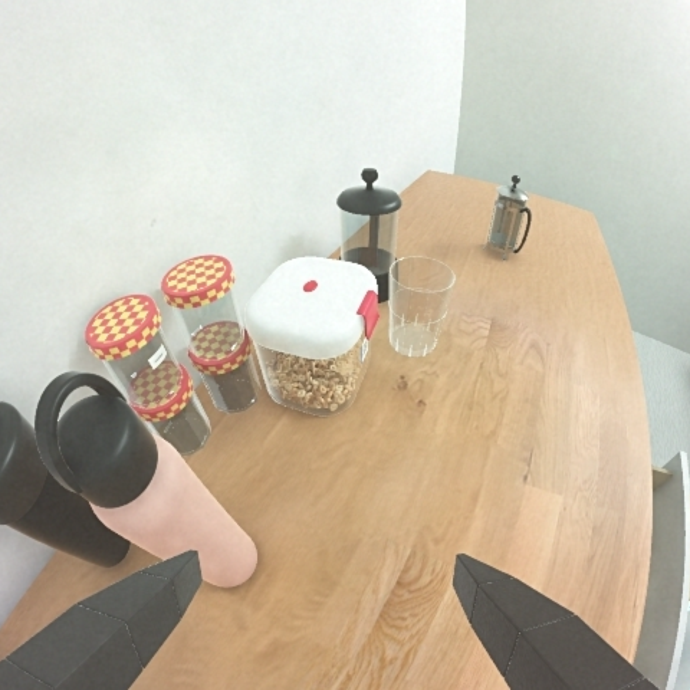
claw tip to the clear cereal container at (304, 308) distance: 30 centimeters
the glass jar at (140, 368) distance (gripper tips): 27 centimeters
fingertip proximity winner the jar at (224, 390) vs the pink water bottle at (173, 493): the pink water bottle
the spot at pixel (82, 120) sideways correction: left: 22 centimeters
